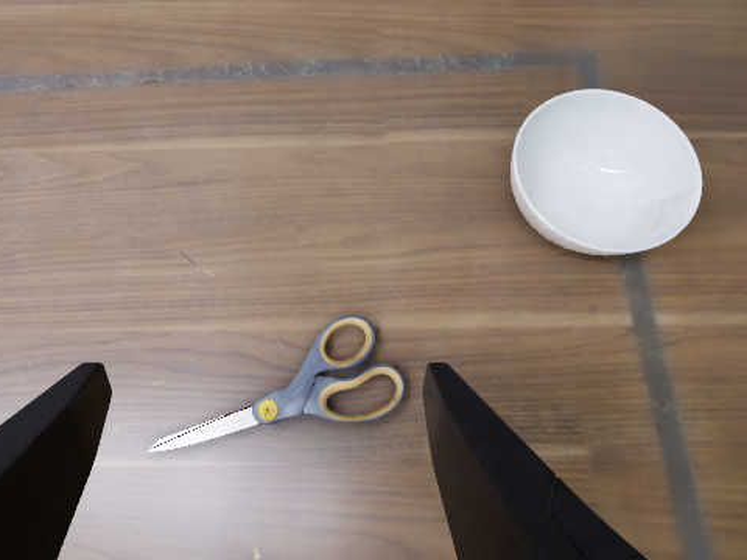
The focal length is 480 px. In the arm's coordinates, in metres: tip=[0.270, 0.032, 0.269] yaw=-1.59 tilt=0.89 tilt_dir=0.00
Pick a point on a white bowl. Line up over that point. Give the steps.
White bowl: pixel (638, 198)
Going straight down, the gripper lands at: (310, 411)
Offset right in the image ≈ 0.276 m
Offset up in the image ≈ 0.171 m
Image right, in the arm's axes = (cos(yaw), sin(yaw)) = (cos(-1.59), sin(-1.59)) = (-0.019, -1.000)
Image up, in the arm's axes = (-sin(yaw), cos(yaw)) = (1.000, -0.019)
Move = offset right * image right + offset up * image up = 0.276 * (-0.019, -1.000) + 0.171 * (1.000, -0.019) = (0.166, -0.279) m
Target = tip + move = (0.270, 0.032) + (0.166, -0.279) = (0.436, -0.247) m
Distance to move = sqrt(0.166^2 + (-0.279)^2) = 0.325 m
Lined up to begin with (within 0.02 m)? 0.325 >= 0.02, so no
